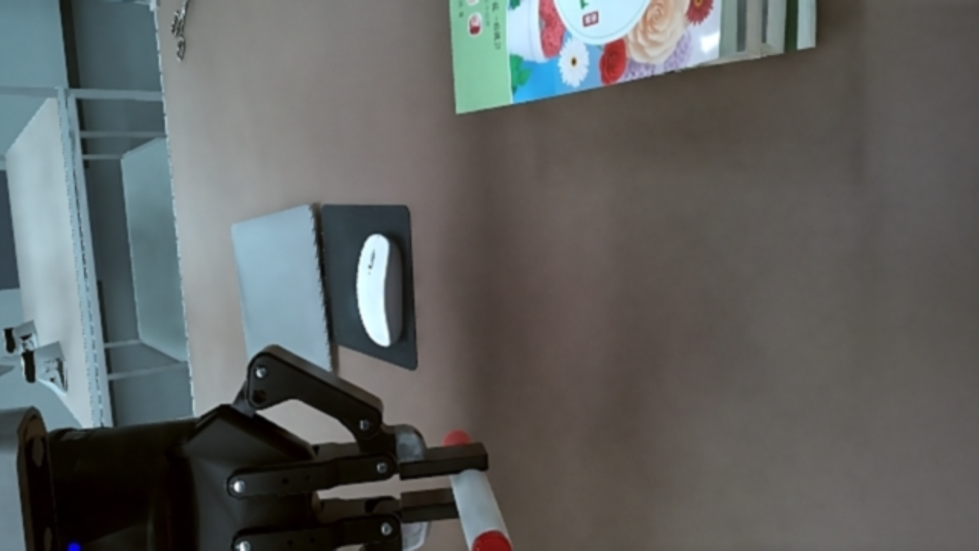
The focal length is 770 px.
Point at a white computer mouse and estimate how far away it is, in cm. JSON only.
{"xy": [386, 323], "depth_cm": 75.0}
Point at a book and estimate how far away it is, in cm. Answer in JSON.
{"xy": [794, 23], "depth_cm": 38.4}
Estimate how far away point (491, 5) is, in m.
0.52
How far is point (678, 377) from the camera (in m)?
0.48
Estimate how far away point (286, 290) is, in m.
0.98
